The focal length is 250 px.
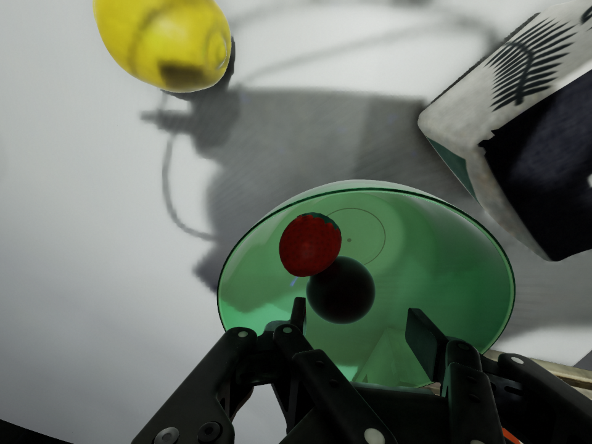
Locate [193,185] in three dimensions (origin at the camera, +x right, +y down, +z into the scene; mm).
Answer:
(-80, -28, 199)

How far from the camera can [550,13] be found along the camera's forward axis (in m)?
0.112

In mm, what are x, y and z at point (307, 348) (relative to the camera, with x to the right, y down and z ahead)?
(5, 50, 99)

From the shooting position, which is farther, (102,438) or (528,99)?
(102,438)

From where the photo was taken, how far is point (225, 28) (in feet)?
0.410

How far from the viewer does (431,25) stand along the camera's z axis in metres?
0.134

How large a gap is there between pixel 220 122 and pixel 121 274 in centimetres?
19.2

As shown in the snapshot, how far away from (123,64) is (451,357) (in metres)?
0.196

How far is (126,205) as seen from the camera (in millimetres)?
215

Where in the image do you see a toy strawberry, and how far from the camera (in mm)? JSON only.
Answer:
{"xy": [318, 240], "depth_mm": 162}

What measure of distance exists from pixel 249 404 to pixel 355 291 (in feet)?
1.008

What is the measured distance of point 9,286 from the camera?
0.935 ft

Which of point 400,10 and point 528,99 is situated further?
point 400,10

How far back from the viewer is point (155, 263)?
0.801ft

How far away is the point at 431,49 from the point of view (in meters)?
0.140

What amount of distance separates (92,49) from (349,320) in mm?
241

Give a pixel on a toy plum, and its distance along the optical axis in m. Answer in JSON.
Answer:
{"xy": [351, 282], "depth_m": 0.171}

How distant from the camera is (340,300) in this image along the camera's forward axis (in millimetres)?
168

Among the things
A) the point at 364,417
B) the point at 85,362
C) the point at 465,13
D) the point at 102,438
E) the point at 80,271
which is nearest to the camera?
the point at 364,417
